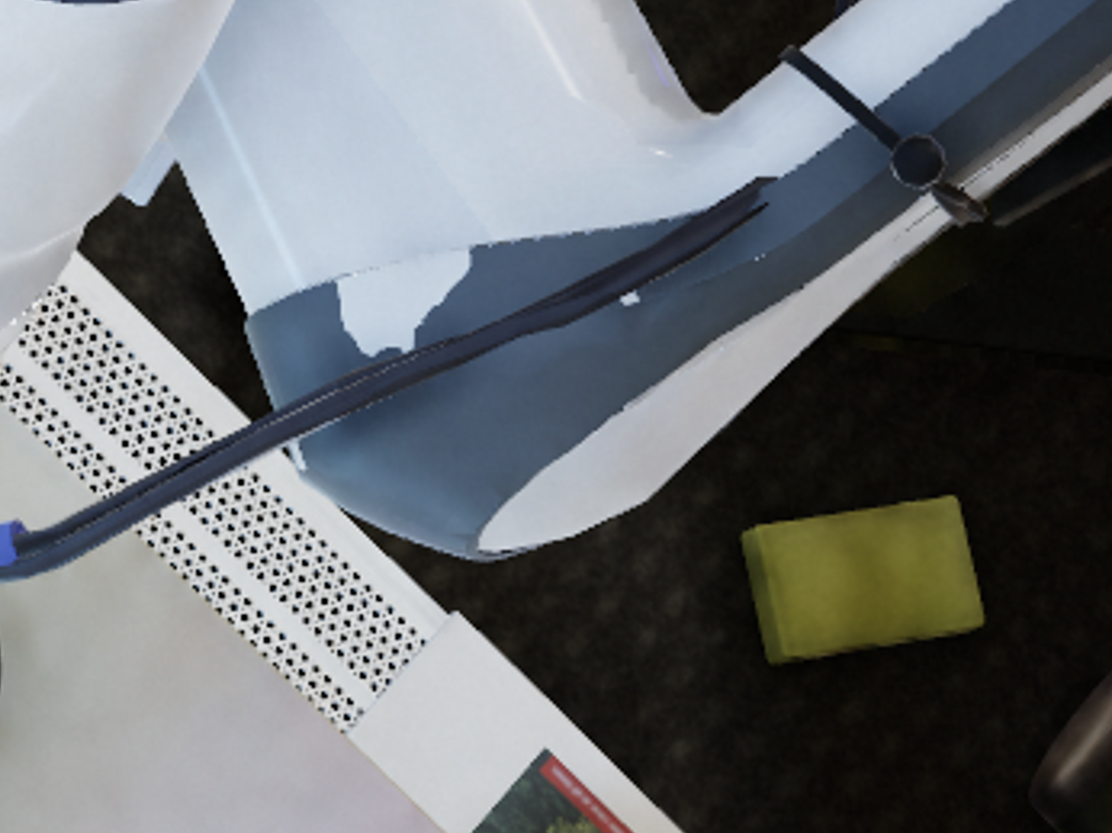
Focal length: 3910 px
If I'm looking through this camera, how far away is the yellow sponge, in centimeters? A rough figure will do.
196 centimeters
Actual length of the yellow sponge, please. Report lengths in centimeters. A rough figure will do.
12 centimeters
Exceeds 17 centimeters in width: the yellow sponge? (Y/N)
N
